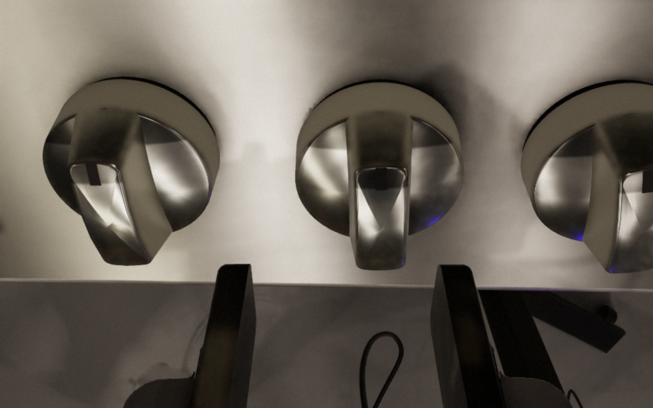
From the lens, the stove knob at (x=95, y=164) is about six inches away.
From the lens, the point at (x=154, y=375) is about fifty-seven inches away.
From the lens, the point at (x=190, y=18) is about seven inches away.
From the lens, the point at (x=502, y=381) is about five inches away.
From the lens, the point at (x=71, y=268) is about nine inches away.
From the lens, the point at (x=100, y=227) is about seven inches away.
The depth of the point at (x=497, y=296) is forty-five inches.
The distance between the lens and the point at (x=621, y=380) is fifty-five inches.
